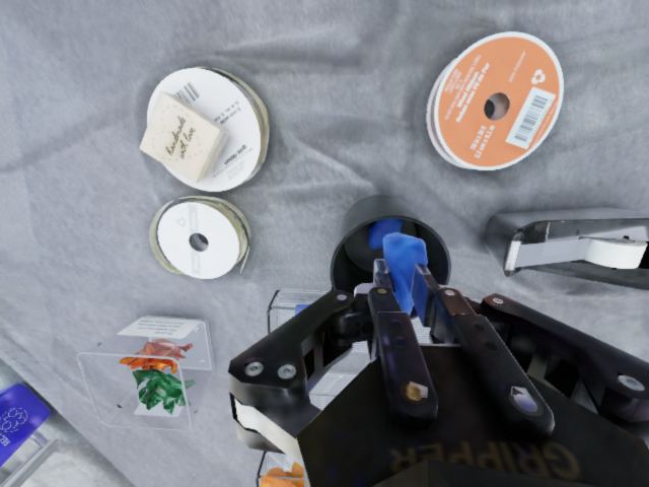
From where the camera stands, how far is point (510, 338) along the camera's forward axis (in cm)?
11.6

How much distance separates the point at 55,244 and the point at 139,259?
94mm

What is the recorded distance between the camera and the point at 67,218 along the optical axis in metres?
0.315

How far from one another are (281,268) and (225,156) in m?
0.127

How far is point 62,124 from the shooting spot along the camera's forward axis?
280 millimetres

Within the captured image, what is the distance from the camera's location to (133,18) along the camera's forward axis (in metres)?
0.242

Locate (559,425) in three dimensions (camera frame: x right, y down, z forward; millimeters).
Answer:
(57, 44, 63)

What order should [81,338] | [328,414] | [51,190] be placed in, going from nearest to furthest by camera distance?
[328,414] < [51,190] < [81,338]

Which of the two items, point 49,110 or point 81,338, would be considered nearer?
point 49,110

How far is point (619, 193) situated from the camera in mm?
248

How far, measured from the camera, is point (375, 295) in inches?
4.62

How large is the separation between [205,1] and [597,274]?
403 millimetres

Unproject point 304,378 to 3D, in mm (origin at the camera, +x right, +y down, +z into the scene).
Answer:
(-5, 39, 79)

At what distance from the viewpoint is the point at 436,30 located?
0.718 ft

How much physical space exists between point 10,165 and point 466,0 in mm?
453

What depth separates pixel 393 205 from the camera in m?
0.205

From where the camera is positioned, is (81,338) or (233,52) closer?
(233,52)
